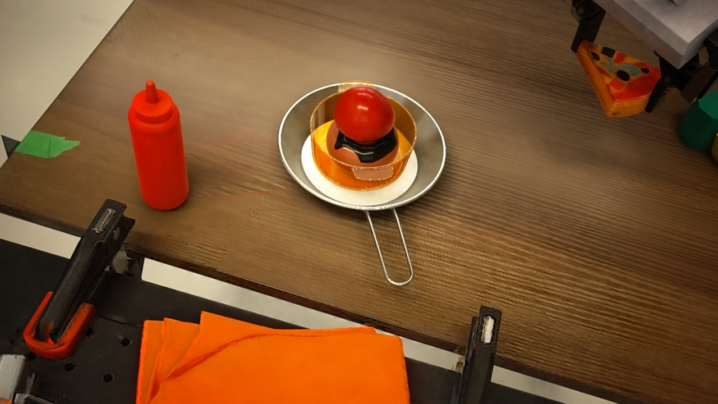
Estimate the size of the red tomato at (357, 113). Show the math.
True size ≈ 4.7 cm
Edge pixels: (334, 113), (394, 113)
Apparent size = 394 - 334 = 60 px
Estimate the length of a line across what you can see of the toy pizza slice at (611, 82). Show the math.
True size ≈ 5.4 cm
Edge pixels: (584, 71), (648, 99)
Apparent size = √((648 - 584)² + (99 - 71)²) = 70 px
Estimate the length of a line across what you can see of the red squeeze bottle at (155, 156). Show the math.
True size ≈ 3.5 cm
Edge pixels: (135, 159), (184, 153)
Apparent size = √((184 - 135)² + (159 - 153)²) = 49 px
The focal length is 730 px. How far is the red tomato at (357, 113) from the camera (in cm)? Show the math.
Depth = focal length · true size / apparent size = 730 · 4.7 / 60 = 57.2 cm
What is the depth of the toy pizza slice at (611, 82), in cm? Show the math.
Depth = focal length · true size / apparent size = 730 · 5.4 / 70 = 56.3 cm
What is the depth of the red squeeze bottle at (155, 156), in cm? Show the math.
Depth = focal length · true size / apparent size = 730 · 3.5 / 49 = 52.1 cm
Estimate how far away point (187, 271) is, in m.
1.332
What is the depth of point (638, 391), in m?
0.506
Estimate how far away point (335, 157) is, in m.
0.577
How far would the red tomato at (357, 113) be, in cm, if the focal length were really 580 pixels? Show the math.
Depth = focal length · true size / apparent size = 580 · 4.7 / 60 = 45.4 cm
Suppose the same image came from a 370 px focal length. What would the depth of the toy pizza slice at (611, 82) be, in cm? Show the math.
Depth = focal length · true size / apparent size = 370 · 5.4 / 70 = 28.5 cm
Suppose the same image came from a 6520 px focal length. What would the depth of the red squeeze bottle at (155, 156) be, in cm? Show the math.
Depth = focal length · true size / apparent size = 6520 · 3.5 / 49 = 465.7 cm
